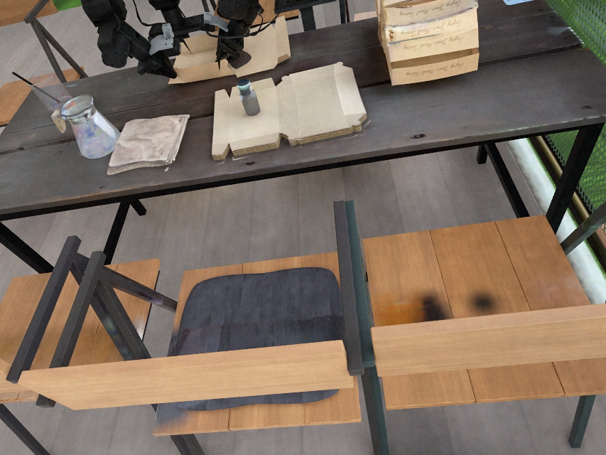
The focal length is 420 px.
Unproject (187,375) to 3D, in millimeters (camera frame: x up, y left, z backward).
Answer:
(-197, 155, -556)

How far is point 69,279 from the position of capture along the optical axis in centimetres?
117.0

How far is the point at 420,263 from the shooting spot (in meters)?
0.98

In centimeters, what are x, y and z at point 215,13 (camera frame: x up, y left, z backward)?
(109.3, 44.7, -212.5)

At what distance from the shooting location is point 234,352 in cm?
53.6

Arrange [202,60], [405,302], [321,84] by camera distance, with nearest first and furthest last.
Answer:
[405,302] < [321,84] < [202,60]

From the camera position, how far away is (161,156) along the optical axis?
1.01 meters

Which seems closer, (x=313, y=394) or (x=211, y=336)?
(x=313, y=394)

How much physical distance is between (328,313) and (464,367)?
41.2 centimetres

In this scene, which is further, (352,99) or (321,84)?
(321,84)

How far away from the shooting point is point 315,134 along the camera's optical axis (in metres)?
0.94

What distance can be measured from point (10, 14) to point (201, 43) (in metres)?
1.22

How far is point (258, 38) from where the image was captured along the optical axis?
131.2 centimetres

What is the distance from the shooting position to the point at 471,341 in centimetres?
51.9

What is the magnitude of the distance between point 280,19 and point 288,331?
0.97m

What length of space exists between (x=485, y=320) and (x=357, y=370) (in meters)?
0.17

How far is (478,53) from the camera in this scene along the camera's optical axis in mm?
921
